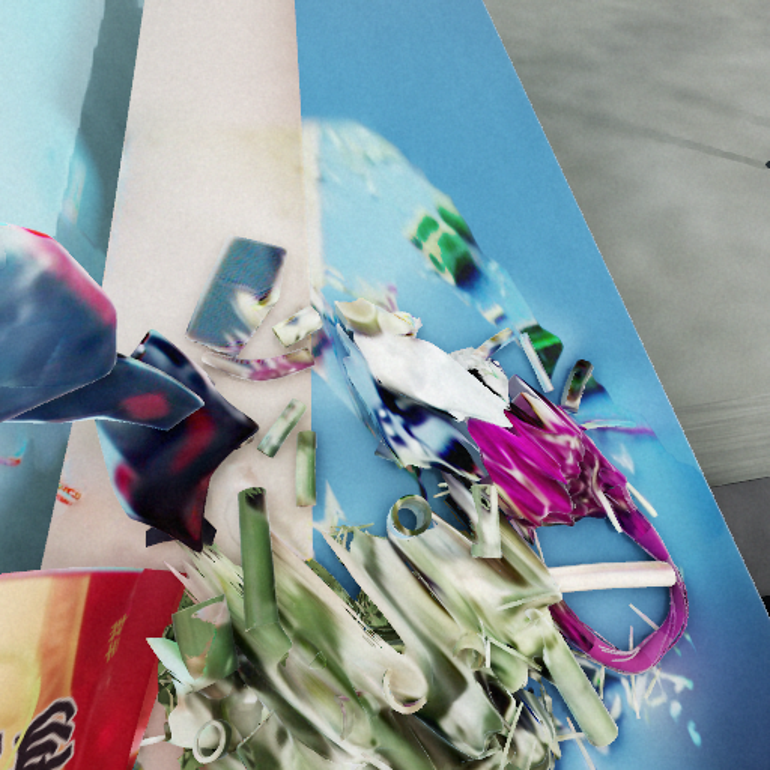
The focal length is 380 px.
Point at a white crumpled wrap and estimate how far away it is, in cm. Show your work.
Pixel: (430, 379)
Endpoints: (372, 368), (507, 391)
Apparent span = √((507 − 372)² + (391 − 368)²) = 137 px
True span ≈ 13.2 cm
Distance from the camera = focal length × true span ÷ apparent span = 380 × 13.2 ÷ 137 = 36.6 cm
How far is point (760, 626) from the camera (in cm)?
32.6
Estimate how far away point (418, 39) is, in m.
0.655
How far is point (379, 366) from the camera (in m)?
0.381
